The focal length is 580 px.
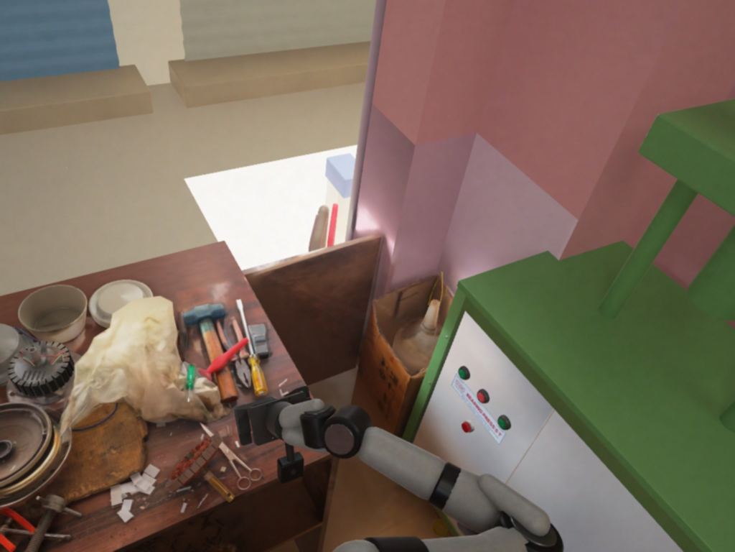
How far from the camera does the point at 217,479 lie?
1.115 meters

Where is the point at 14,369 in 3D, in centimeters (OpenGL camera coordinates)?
(-69.3, -18.4, -113.6)

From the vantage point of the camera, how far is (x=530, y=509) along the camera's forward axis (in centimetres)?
74.6

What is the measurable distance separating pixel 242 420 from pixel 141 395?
331 mm

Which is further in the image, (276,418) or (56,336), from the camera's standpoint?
(56,336)

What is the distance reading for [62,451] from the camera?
1.082 meters

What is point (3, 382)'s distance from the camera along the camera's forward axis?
120.1 cm

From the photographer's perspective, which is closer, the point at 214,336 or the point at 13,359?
the point at 13,359

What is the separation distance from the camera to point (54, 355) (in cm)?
116.8

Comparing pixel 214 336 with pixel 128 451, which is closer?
pixel 128 451

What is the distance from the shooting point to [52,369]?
1144 millimetres

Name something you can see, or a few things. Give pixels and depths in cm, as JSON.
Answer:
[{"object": "pliers", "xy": [244, 369], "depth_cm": 132.9}, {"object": "beige bowl", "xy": [47, 305], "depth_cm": 137.9}, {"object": "gear puller", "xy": [38, 535], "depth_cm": 101.2}, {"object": "translucent plastic bag", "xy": [139, 368], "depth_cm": 118.9}, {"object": "sledge hammer", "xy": [208, 311], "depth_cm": 140.4}]

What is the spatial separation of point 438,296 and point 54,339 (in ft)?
3.869

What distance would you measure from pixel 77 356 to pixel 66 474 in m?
0.250

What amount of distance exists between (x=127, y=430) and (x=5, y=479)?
225mm

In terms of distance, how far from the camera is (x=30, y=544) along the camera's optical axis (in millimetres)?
1003

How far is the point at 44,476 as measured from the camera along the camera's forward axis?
105.0cm

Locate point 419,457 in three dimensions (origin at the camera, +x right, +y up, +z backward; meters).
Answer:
(0.074, -0.256, -0.817)
